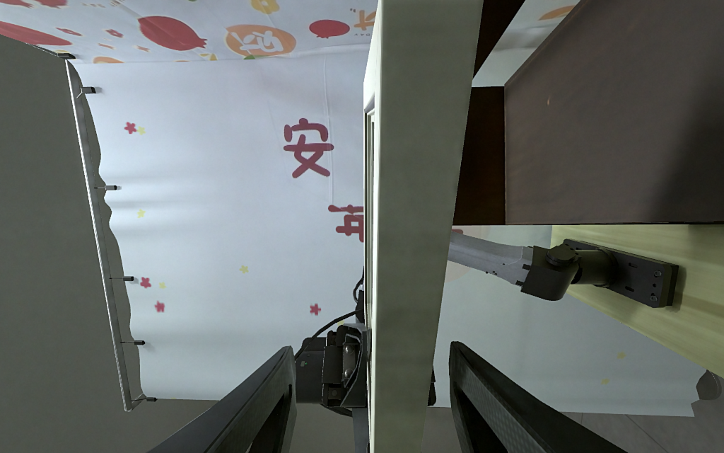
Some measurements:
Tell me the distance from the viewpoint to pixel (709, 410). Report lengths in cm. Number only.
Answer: 90.9
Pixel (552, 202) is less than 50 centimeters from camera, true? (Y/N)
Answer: Y
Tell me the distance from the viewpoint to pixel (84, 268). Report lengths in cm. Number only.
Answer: 136.9
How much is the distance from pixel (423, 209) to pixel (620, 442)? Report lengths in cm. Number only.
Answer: 201.0
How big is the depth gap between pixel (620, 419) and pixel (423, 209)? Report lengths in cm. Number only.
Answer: 117.7
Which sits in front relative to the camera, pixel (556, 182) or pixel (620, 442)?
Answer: pixel (556, 182)
